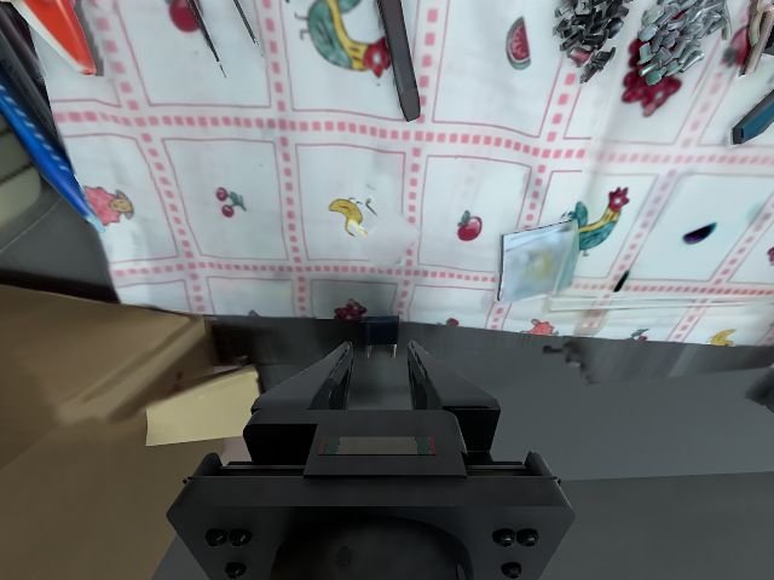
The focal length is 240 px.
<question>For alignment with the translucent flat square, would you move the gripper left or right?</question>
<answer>right</answer>
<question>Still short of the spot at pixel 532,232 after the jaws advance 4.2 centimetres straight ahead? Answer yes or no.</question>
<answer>no</answer>
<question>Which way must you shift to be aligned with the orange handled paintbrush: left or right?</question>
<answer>left</answer>
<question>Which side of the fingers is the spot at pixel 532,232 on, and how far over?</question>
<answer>9.6 centimetres right</answer>
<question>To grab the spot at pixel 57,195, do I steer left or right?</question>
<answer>left</answer>
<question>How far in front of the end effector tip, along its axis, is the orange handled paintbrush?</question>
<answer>0.6 centimetres</answer>
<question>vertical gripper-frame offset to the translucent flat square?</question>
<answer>6.4 centimetres up</answer>
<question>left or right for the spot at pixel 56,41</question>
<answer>left</answer>
